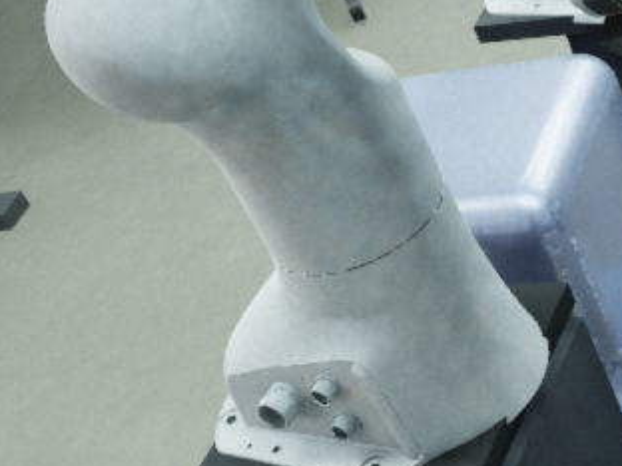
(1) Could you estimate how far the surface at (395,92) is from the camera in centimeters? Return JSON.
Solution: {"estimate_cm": 93.5}
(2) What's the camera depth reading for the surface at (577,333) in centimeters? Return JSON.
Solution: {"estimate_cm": 107.2}
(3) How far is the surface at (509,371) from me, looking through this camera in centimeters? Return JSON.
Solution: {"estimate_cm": 101.0}
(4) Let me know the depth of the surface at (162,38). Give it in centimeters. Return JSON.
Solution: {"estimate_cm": 79.2}
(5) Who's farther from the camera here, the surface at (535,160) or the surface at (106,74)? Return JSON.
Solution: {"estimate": "surface at (535,160)"}
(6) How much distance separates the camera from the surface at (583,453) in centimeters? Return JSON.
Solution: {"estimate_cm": 107.2}
